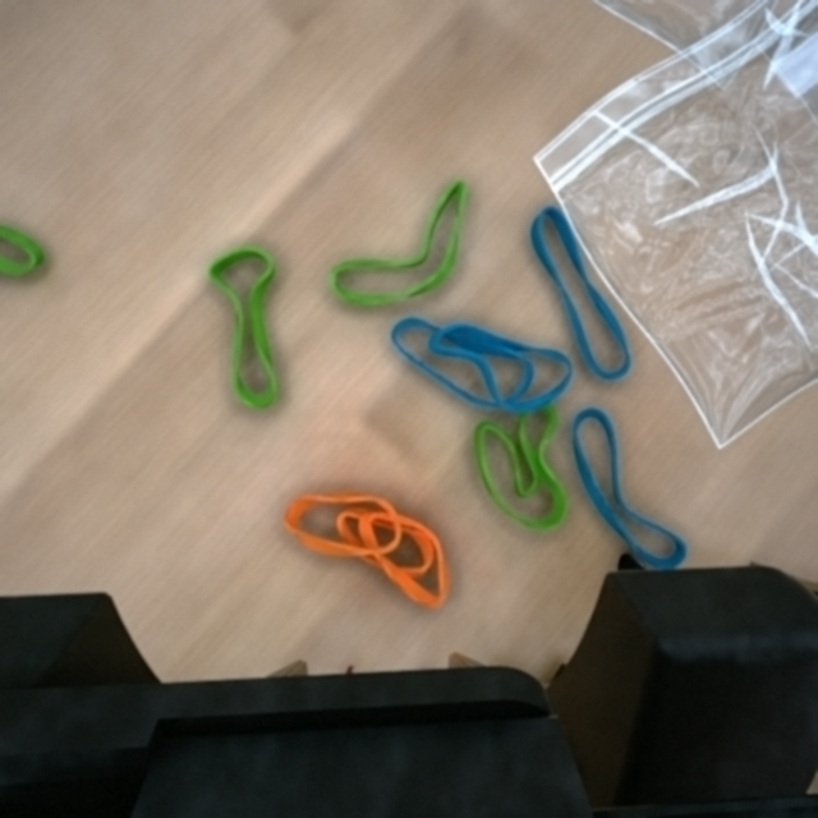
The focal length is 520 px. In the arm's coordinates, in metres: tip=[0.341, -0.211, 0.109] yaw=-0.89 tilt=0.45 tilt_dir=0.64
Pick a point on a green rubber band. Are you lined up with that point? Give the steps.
Green rubber band: pixel (256, 403)
Spot straight below the gripper: (376, 596)
Error right in the picture ≈ -0.046 m
Error up in the picture ≈ 0.082 m
Picture right, in the arm's axes = (cos(yaw), sin(yaw)) = (cos(-0.89), sin(-0.89)) = (0.629, -0.777)
Picture up, in the arm's axes = (-sin(yaw), cos(yaw)) = (0.777, 0.629)
Move = error right × picture right + error up × picture up = -0.046 × (0.629, -0.777) + 0.082 × (0.777, 0.629) = (0.035, 0.087) m
New position = tip + move = (0.341, -0.211) + (0.035, 0.087) = (0.376, -0.124) m
Length of the move = √(0.035² + 0.087²) = 0.094 m
Lined up (within 0.02 m)? 0.094 ≥ 0.02, so no
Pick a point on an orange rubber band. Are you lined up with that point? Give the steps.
Orange rubber band: pixel (334, 548)
Spot straight below the gripper: (376, 596)
Error right in the picture ≈ -0.016 m
Error up in the picture ≈ 0.023 m
Picture right, in the arm's axes = (cos(yaw), sin(yaw)) = (cos(-0.89), sin(-0.89)) = (0.629, -0.777)
Picture up, in the arm's axes = (-sin(yaw), cos(yaw)) = (0.777, 0.629)
Move = error right × picture right + error up × picture up = -0.016 × (0.629, -0.777) + 0.023 × (0.777, 0.629) = (0.008, 0.027) m
New position = tip + move = (0.341, -0.211) + (0.008, 0.027) = (0.349, -0.184) m
Length of the move = √(0.008² + 0.027²) = 0.028 m
Lined up (within 0.02 m)? 0.028 ≥ 0.02, so no
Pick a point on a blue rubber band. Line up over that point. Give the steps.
Blue rubber band: pixel (675, 561)
Spot straight below the gripper: (376, 596)
Error right in the picture ≈ 0.128 m
Error up in the picture ≈ 0.009 m
Picture right, in the arm's axes = (cos(yaw), sin(yaw)) = (cos(-0.89), sin(-0.89)) = (0.629, -0.777)
Picture up, in the arm's axes = (-sin(yaw), cos(yaw)) = (0.777, 0.629)
Move = error right × picture right + error up × picture up = 0.128 × (0.629, -0.777) + 0.009 × (0.777, 0.629) = (0.088, -0.094) m
New position = tip + move = (0.341, -0.211) + (0.088, -0.094) = (0.429, -0.305) m
Length of the move = √(0.088² + (-0.094)²) = 0.129 m
Lined up before moving (within 0.02 m)? 0.129 ≥ 0.02, so no
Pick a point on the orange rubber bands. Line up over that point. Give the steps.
Orange rubber bands: pixel (410, 588)
Spot straight below the gripper: (376, 596)
Error right in the picture ≈ 0.013 m
Error up in the picture ≈ 0.007 m
Picture right, in the arm's axes = (cos(yaw), sin(yaw)) = (cos(-0.89), sin(-0.89)) = (0.629, -0.777)
Picture up, in the arm's axes = (-sin(yaw), cos(yaw)) = (0.777, 0.629)
Move = error right × picture right + error up × picture up = 0.013 × (0.629, -0.777) + 0.007 × (0.777, 0.629) = (0.014, -0.006) m
New position = tip + move = (0.341, -0.211) + (0.014, -0.006) = (0.355, -0.217) m
Length of the move = √(0.014² + (-0.006)²) = 0.015 m
Lined up before moving (within 0.02 m)? 0.015 < 0.02, so yes
